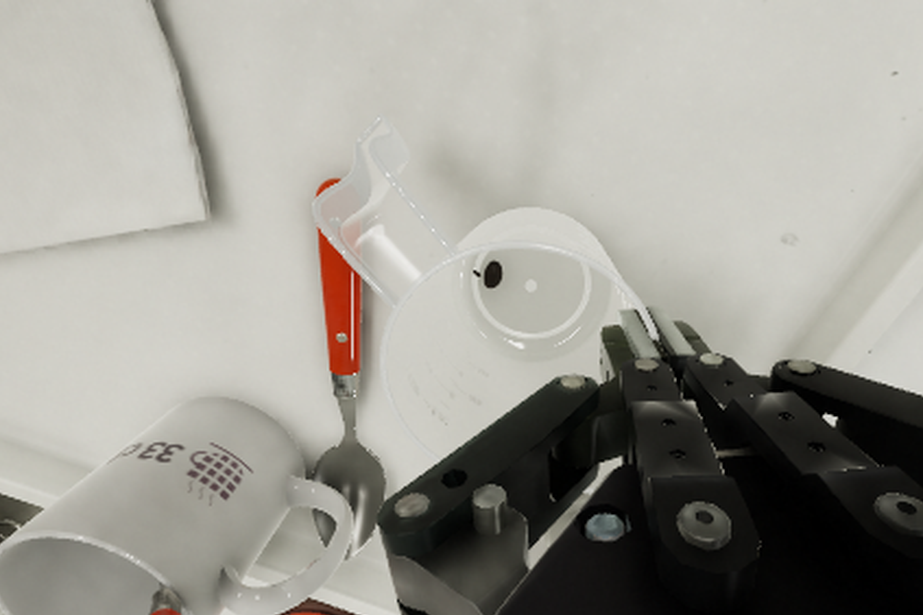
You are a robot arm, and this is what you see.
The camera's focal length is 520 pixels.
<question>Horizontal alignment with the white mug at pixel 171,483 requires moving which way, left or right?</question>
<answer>Left</answer>
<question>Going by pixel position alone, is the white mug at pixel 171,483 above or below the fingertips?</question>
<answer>Below</answer>
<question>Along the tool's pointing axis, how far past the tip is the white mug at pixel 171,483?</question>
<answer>Around 12 millimetres</answer>
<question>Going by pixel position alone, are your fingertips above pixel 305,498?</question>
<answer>Yes</answer>
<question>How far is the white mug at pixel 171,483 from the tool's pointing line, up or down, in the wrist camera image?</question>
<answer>70 millimetres down</answer>
